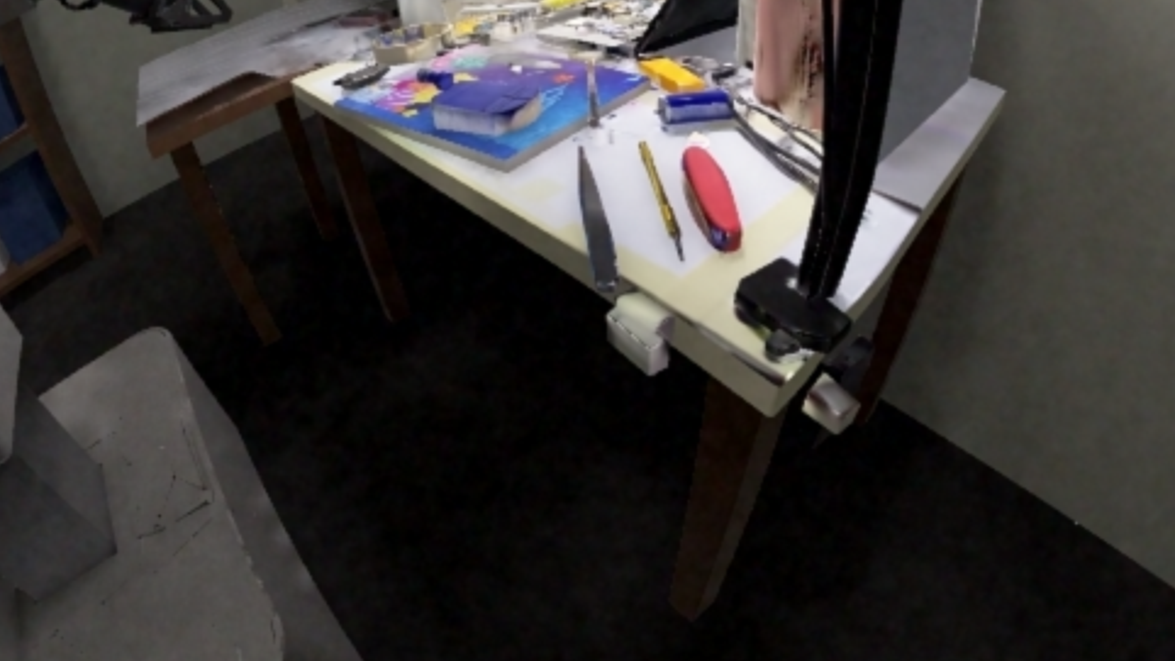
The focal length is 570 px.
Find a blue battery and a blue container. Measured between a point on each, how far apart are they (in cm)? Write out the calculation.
Blue battery: pixel (708, 110), depth ≈ 32.9 cm
Blue container: pixel (461, 113), depth ≈ 32.9 cm
Gap in the image plane ≈ 14.9 cm
Depth gap = 32.9 - 32.9 = 0.0 cm
Total distance = √(gap in the image plane² + depth gap²) = √(14.9² + 0.0²) = 14.9 cm
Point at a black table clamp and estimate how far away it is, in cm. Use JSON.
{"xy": [793, 310], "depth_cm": 19.7}
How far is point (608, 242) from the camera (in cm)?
24.2
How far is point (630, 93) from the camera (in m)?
0.374
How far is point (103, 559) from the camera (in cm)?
33.4
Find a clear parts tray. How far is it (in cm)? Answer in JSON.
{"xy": [554, 25], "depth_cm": 47.0}
